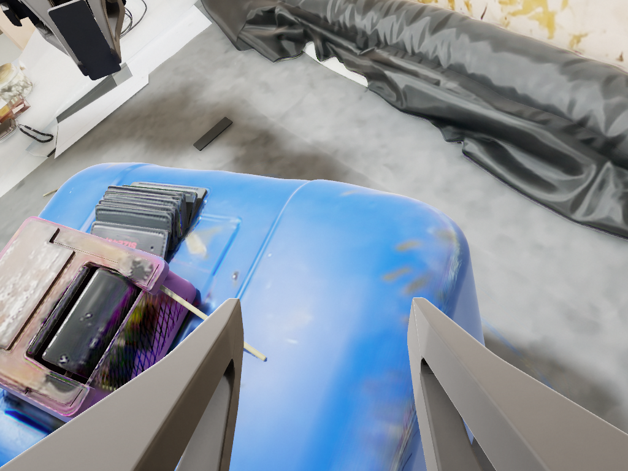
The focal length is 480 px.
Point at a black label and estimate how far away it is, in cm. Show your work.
Location: (72, 29)
Endpoints: (69, 47), (101, 30)
Size in the image = √((101 - 69)² + (47 - 30)²) = 36 px
Actual size ≈ 2.4 cm
Depth = focal length · actual size / size in the image = 480 · 2.4 / 36 = 32.0 cm
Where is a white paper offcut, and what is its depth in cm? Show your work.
Location: (73, 132)
Endpoints: (57, 140), (148, 66)
Size in the image = √((148 - 57)² + (140 - 66)²) = 117 px
Actual size ≈ 22.1 cm
Depth = focal length · actual size / size in the image = 480 · 22.1 / 117 = 90.7 cm
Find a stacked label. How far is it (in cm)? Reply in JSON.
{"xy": [140, 214], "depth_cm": 29.7}
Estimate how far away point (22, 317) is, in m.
0.229
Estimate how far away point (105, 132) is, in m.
0.845
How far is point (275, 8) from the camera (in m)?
0.797
